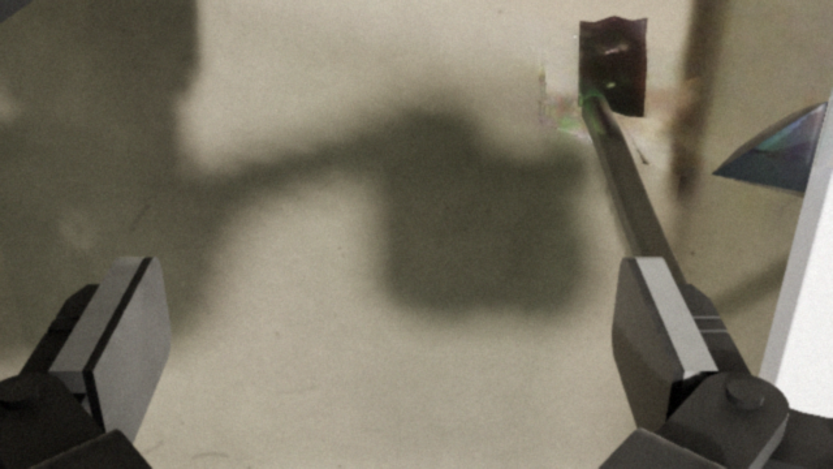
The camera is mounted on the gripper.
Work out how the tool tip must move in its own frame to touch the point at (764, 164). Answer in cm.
right by 22.1 centimeters, down by 13.3 centimeters, forward by 35.8 centimeters
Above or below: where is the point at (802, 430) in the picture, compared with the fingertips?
below
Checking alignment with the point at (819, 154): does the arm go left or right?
right
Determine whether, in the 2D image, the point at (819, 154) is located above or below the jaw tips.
above
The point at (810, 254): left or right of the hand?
right
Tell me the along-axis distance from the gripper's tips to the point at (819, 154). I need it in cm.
31.8 centimeters
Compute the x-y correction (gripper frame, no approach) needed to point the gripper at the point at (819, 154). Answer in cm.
right by 23.4 centimeters, down by 10.9 centimeters
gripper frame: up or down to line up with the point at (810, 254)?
down
